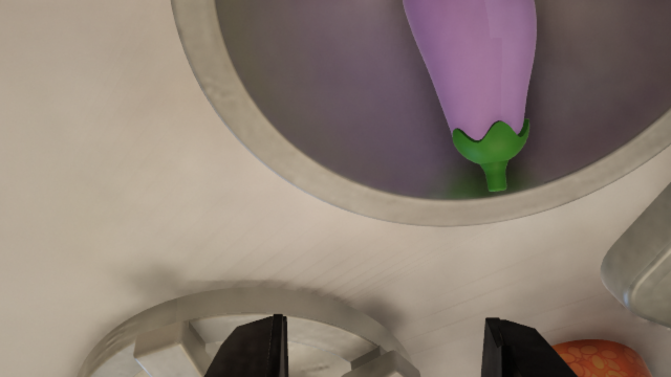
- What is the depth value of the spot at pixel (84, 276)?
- 9.6 inches
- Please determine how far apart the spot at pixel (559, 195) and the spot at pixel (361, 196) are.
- 2.5 inches
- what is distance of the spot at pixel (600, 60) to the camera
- 9.5 inches
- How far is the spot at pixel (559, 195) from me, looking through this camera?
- 9.4 inches
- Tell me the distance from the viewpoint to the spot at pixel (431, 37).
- 8.7 inches
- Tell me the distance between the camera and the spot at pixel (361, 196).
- 9.1 inches
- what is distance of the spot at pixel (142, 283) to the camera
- 9.7 inches
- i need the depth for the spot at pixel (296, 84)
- 9.2 inches
